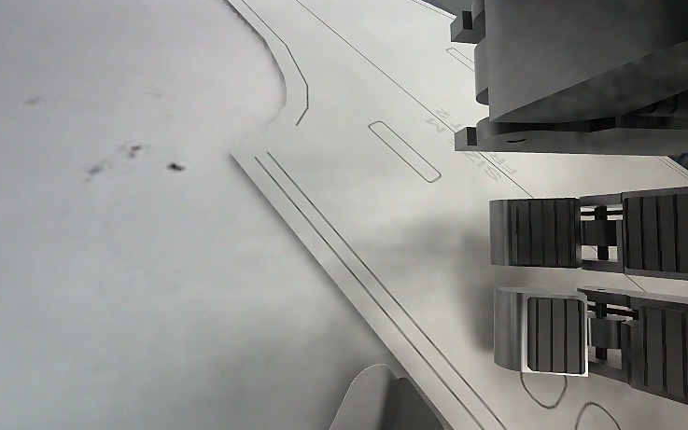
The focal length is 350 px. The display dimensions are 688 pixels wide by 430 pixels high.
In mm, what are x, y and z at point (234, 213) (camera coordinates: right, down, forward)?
(-39, -1, 126)

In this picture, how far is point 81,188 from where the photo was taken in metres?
0.12

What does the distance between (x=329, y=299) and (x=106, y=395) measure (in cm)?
6.3

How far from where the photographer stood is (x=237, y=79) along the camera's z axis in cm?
17.1

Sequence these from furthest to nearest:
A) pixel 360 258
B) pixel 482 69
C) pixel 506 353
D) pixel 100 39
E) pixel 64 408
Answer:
1. pixel 100 39
2. pixel 360 258
3. pixel 506 353
4. pixel 64 408
5. pixel 482 69

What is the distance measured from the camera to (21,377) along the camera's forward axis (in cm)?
8.4

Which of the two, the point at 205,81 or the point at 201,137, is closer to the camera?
the point at 201,137

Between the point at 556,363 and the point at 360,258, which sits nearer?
the point at 556,363

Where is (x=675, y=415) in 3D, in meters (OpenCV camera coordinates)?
(0.114, 0.069, 0.122)

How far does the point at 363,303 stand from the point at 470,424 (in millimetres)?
46

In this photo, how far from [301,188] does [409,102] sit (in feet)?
0.31

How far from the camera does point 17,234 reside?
0.10 m

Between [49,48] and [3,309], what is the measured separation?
0.388ft

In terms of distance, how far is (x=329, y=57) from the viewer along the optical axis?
200 millimetres

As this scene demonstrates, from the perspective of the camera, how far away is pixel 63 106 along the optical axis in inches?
5.28

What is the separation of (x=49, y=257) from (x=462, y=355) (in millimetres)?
127

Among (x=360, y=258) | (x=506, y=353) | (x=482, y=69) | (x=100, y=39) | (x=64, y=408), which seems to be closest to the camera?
(x=482, y=69)

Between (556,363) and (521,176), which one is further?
(521,176)

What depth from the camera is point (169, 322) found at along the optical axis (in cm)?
10.0

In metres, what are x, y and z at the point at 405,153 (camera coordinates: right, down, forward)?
(0.029, -0.029, 0.167)

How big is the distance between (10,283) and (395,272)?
0.367ft

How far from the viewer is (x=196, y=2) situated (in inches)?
8.00

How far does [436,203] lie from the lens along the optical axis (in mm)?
153
